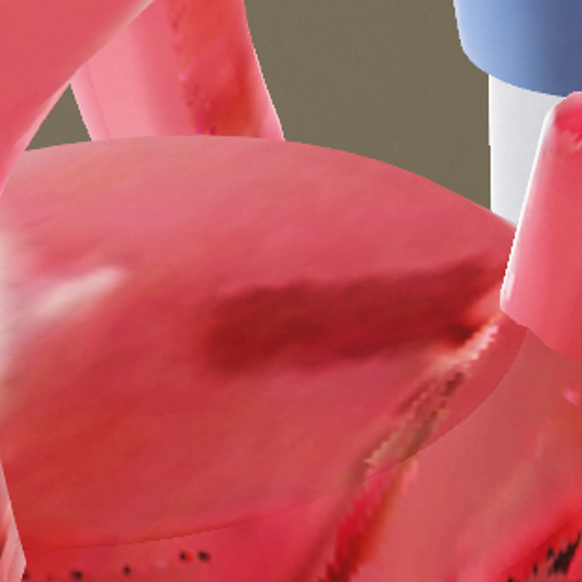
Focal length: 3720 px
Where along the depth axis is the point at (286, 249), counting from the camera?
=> 437 millimetres
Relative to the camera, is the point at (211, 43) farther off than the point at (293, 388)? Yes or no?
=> Yes
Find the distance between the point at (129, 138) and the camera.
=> 469 millimetres
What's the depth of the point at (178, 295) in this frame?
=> 428 millimetres
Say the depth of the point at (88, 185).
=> 457 millimetres
